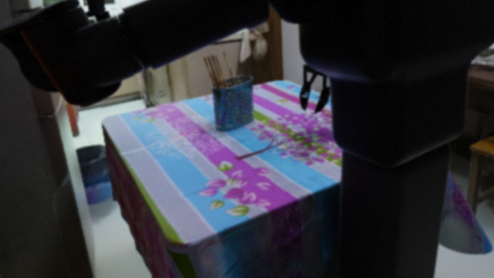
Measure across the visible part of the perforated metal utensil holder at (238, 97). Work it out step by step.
Real size ~ 17.2 cm
Edges: (231, 78), (234, 130)
Apparent size = sqrt((234 - 231)**2 + (130 - 78)**2) = 52 px
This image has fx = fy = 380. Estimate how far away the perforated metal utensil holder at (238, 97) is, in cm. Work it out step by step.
Distance = focal length * real size / apparent size = 380 * 17.2 / 52 = 125.7 cm
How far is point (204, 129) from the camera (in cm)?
117.7
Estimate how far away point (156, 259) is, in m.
0.837
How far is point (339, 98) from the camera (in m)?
0.653
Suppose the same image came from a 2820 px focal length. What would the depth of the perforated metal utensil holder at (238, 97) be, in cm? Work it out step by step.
Distance = focal length * real size / apparent size = 2820 * 17.2 / 52 = 932.8 cm
